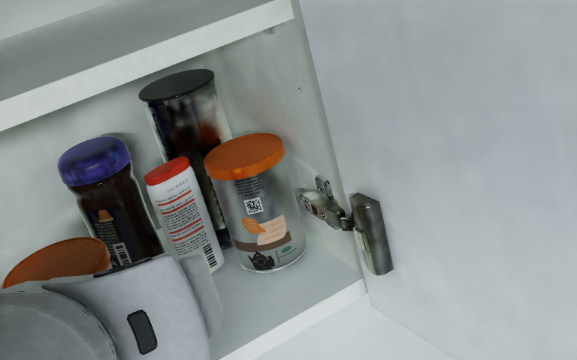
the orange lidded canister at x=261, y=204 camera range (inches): 24.0
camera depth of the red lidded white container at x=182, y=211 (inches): 24.8
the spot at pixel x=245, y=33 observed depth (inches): 19.4
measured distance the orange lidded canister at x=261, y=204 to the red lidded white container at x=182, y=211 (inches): 3.1
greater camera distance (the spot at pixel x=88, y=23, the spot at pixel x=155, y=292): spot at pixel x=88, y=23
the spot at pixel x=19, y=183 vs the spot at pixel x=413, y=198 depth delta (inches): 8.3
